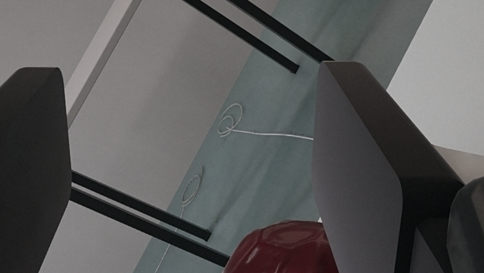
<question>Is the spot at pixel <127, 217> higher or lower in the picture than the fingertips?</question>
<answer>lower</answer>
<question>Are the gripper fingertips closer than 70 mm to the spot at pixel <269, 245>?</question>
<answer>nope</answer>
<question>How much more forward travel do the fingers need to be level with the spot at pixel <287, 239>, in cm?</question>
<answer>12.0 cm</answer>
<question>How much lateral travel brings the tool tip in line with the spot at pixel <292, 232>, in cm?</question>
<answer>right by 3.9 cm</answer>
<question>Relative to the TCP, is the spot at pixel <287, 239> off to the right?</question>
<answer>yep</answer>
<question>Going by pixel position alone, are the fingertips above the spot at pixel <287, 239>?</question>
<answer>yep</answer>
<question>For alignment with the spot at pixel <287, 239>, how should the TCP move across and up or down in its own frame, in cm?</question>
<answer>right by 3.6 cm / down by 10.7 cm</answer>
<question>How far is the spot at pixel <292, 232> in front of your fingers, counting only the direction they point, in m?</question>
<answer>0.125 m</answer>
